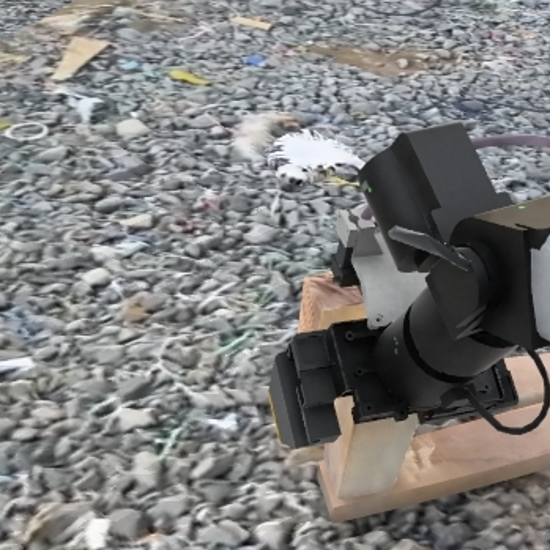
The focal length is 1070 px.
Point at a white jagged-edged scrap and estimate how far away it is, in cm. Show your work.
Location: (295, 169)
Edges: (268, 164), (349, 147)
Apparent size = √((349 - 268)² + (164 - 147)²) = 83 px
True size ≈ 9.4 cm
Distance from the camera = focal length · true size / apparent size = 1070 · 9.4 / 83 = 121.2 cm
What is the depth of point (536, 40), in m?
1.530
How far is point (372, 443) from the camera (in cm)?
71.4
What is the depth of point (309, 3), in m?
1.609
